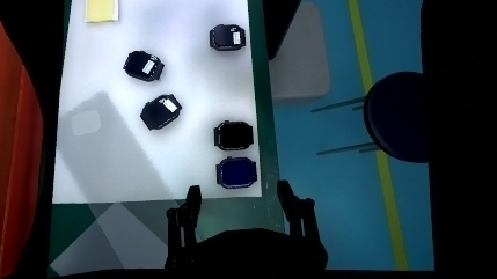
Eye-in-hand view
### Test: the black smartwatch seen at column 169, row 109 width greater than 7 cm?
no

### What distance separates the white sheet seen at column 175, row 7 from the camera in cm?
30.7

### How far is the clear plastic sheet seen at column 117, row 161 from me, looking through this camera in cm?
26.4

